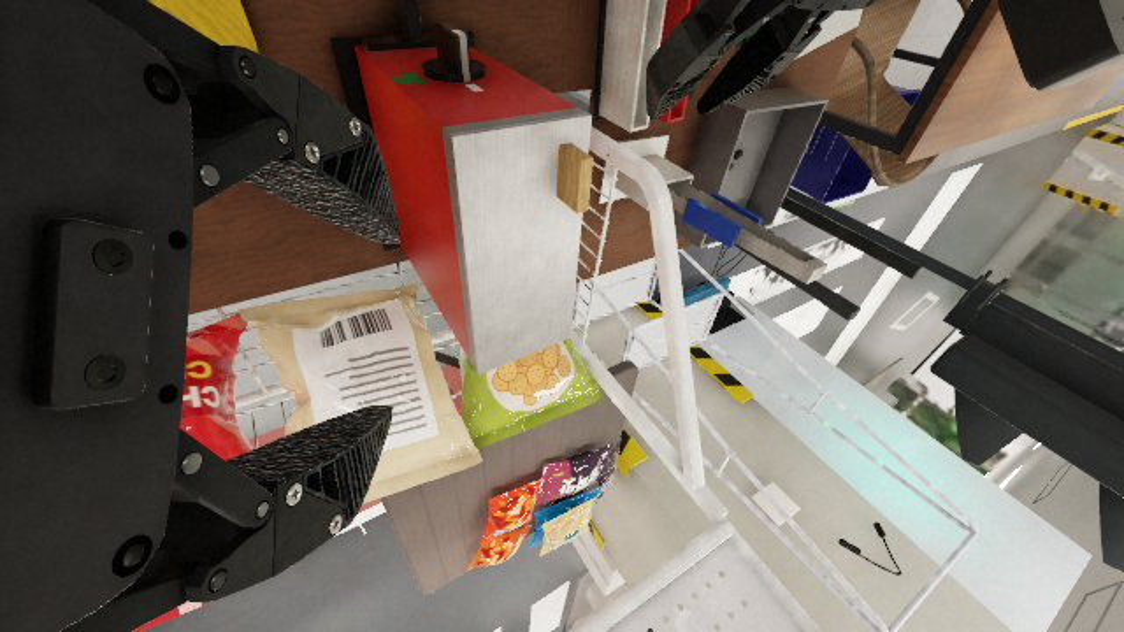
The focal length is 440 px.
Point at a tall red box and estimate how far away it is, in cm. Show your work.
Pixel: (503, 278)
Edges: (446, 22), (531, 354)
Span in the image = √((531 − 446)² + (354 − 22)²) = 343 px
Real span ≈ 20.8 cm
Depth = focal length × real span ÷ span in the image = 440 × 20.8 ÷ 343 = 26.7 cm
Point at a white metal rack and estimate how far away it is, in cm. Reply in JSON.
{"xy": [694, 316], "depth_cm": 181.3}
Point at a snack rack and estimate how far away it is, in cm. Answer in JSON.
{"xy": [742, 574], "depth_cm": 38.4}
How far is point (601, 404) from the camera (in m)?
1.29
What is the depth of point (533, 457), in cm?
126.2
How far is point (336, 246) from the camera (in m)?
0.39
